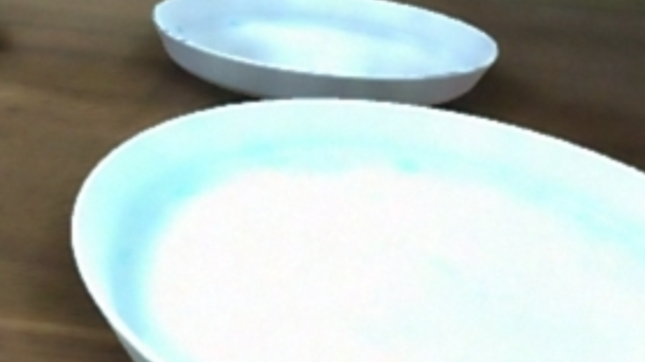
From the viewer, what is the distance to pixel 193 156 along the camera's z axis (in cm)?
24.9

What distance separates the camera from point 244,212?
23.2 centimetres

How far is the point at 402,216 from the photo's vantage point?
24.3cm

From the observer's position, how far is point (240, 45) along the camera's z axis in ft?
1.345

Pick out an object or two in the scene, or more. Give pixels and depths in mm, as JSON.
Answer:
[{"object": "white plate", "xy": [235, 40], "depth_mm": 418}]

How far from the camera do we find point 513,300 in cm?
20.7

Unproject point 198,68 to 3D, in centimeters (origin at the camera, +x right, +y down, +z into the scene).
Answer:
(-6.0, -5.4, 34.1)

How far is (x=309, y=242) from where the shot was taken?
22.0 cm

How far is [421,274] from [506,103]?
20.4 cm

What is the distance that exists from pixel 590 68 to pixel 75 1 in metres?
0.345

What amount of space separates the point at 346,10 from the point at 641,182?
269mm

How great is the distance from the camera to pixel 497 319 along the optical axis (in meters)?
0.198

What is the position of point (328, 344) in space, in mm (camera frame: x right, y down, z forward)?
(1, 39, 178)

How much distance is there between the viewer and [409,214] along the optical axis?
0.246 metres
